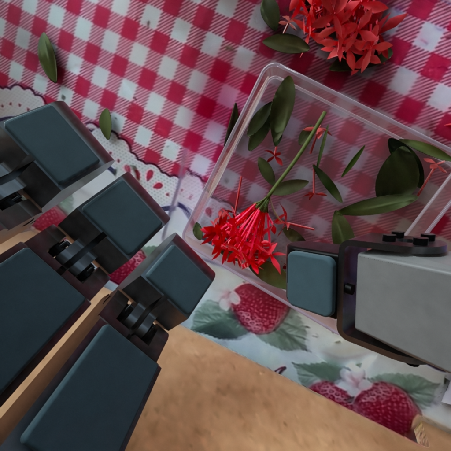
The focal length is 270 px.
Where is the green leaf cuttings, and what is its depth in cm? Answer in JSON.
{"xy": [399, 175], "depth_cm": 14.2}
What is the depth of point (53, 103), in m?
0.087
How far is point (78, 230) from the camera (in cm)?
9.1
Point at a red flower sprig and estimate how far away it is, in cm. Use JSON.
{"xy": [239, 239], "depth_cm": 15.1}
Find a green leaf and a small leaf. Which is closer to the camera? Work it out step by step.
Green leaf: pixel (44, 58), depth ≈ 17.8 cm
Small leaf: pixel (289, 44), depth ≈ 14.2 cm
Depths: 14.2 < 17.8
Closer: small leaf
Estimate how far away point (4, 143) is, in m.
0.079
